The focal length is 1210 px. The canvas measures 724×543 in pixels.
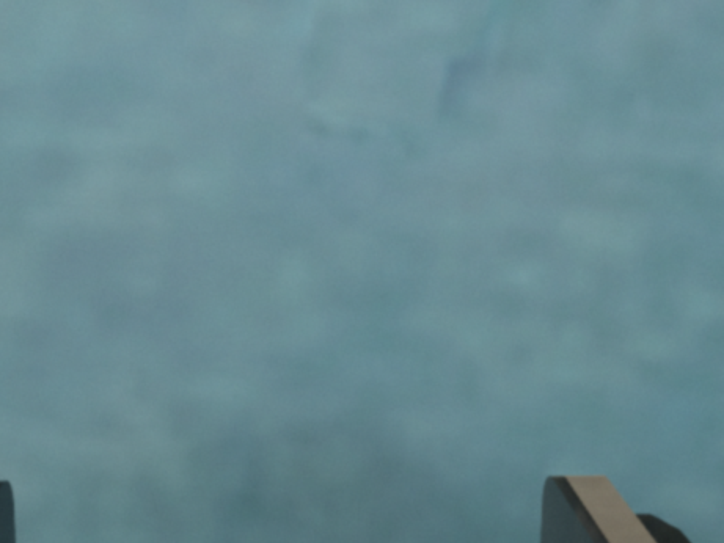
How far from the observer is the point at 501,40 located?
0.737 feet

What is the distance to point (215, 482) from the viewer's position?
0.239 m

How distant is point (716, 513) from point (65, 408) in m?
0.131

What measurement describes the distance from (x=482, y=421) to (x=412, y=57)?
0.072 metres

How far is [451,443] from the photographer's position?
0.240 meters

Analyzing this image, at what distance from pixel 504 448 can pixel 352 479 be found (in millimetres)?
31

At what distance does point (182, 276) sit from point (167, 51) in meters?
0.043

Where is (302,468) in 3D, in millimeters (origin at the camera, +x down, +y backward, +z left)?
(39, -239, 12)

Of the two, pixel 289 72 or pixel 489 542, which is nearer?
pixel 289 72

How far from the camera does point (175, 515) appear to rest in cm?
24.0

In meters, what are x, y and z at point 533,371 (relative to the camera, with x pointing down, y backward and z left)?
(0.019, -0.238, -0.033)

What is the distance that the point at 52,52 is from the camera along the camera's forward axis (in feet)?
0.725

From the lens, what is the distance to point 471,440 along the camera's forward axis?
0.240 m

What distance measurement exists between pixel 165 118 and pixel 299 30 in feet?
0.097

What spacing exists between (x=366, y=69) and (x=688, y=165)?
64 mm

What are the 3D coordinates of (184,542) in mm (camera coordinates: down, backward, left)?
(54, -241, 35)

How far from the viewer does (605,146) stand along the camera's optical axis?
0.753 ft

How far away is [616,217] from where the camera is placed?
232 mm

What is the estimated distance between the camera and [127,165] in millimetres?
226

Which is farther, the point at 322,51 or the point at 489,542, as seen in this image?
the point at 489,542
